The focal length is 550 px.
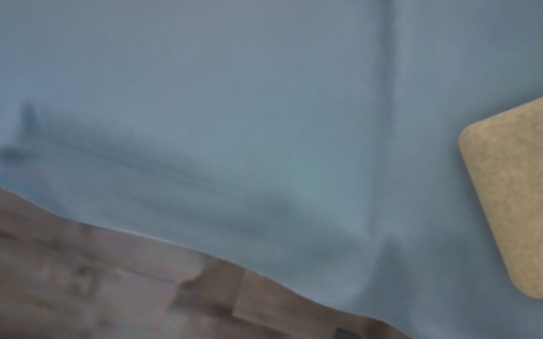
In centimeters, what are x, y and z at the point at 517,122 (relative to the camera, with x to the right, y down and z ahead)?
(9.7, -1.9, 21.6)

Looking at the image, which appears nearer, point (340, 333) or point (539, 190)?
point (539, 190)

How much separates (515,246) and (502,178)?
0.092 feet

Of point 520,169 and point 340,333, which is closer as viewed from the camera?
point 520,169

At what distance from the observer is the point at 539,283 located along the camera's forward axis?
0.217 metres

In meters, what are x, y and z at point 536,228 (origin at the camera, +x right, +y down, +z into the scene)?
(0.104, 0.023, 0.216)

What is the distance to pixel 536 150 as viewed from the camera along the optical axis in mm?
215

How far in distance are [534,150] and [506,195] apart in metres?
0.021

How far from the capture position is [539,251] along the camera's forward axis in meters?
0.216

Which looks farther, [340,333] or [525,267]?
[340,333]

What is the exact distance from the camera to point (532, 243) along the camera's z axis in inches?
8.52

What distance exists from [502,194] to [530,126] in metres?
0.028

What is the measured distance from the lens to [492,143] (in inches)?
8.55

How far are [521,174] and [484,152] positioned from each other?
0.016 meters

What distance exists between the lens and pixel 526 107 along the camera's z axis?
219 millimetres

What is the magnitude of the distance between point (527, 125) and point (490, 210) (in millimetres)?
37

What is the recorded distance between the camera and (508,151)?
217 mm

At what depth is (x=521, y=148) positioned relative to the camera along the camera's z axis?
216mm

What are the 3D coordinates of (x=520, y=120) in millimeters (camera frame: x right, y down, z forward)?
(98, -19, 216)

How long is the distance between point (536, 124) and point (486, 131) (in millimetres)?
18

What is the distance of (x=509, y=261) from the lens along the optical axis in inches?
8.85
